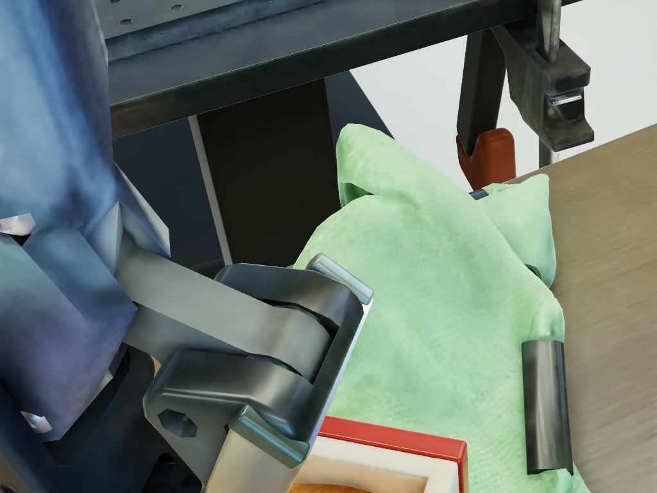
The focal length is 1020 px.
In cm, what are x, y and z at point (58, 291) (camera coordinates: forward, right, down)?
(13.1, -3.5, 0.6)

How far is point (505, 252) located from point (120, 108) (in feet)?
0.620

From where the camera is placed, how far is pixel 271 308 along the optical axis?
0.143 metres

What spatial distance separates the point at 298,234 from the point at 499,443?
12.11 inches

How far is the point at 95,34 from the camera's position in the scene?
13.6 centimetres

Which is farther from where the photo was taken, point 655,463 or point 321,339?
point 655,463

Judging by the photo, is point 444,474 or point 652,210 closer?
point 444,474

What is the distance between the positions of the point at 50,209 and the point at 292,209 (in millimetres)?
489

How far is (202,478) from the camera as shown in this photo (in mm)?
144

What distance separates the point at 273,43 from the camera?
47.6 cm

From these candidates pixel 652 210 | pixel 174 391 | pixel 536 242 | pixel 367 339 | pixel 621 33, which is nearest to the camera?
pixel 174 391

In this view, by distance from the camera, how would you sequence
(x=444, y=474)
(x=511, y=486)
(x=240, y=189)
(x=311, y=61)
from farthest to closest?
1. (x=240, y=189)
2. (x=311, y=61)
3. (x=511, y=486)
4. (x=444, y=474)

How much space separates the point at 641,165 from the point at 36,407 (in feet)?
1.173

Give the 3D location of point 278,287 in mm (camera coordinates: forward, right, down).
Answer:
(146, -7, 6)

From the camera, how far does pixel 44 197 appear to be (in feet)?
0.410

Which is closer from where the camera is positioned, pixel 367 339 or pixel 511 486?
pixel 511 486

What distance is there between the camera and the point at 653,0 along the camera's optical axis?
2.013m

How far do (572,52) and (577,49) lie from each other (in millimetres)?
1475

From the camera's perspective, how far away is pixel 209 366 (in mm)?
136

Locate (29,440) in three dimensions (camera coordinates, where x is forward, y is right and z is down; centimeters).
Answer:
(15.3, -4.5, 2.9)

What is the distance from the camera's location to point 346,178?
1.184ft

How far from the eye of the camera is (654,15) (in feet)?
6.459
